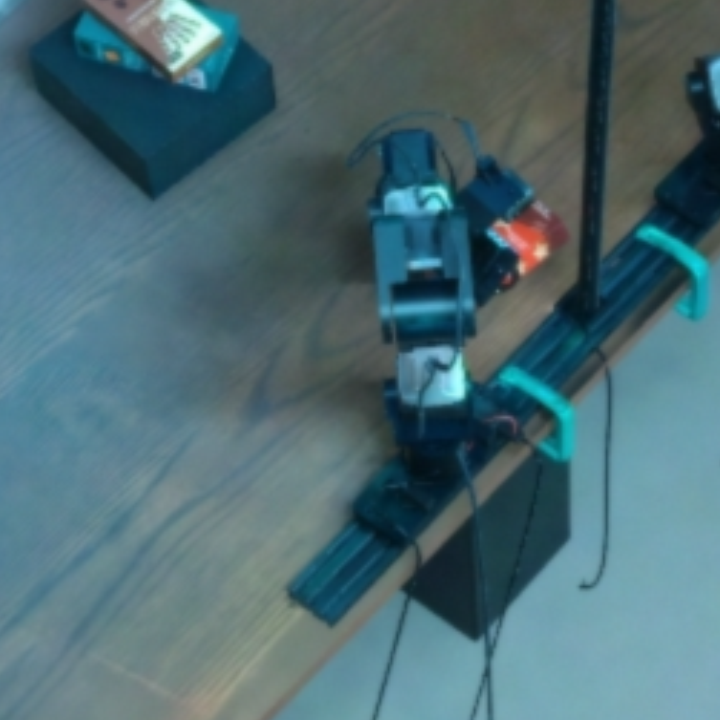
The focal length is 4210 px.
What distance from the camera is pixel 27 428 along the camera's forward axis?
4459 millimetres

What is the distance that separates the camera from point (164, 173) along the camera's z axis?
4588mm

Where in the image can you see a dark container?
[110,98]

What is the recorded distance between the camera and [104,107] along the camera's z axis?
4569 millimetres

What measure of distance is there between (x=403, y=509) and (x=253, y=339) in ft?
0.949

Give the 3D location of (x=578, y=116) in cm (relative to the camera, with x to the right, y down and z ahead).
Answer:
(24.0, -26.8, 463.5)

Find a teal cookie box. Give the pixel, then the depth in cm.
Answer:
[96,35], 457.0 cm

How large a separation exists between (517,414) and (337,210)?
0.350 meters

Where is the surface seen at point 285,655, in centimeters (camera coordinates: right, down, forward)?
(-7.6, 30.3, 430.4)

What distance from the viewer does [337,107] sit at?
4.656 meters

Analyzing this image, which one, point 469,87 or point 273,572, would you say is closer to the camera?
point 273,572

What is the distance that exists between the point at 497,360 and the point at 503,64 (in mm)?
384

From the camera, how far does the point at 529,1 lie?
185.77 inches

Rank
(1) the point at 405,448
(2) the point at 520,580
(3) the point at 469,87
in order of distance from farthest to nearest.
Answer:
1. (2) the point at 520,580
2. (3) the point at 469,87
3. (1) the point at 405,448

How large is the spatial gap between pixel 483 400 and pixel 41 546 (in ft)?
1.593

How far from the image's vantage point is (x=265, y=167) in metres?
4.619

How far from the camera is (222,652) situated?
169.66 inches

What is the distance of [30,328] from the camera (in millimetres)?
4524

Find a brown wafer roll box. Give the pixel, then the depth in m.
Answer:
(182, 41), 4.533 m

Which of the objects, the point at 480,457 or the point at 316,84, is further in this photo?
the point at 316,84
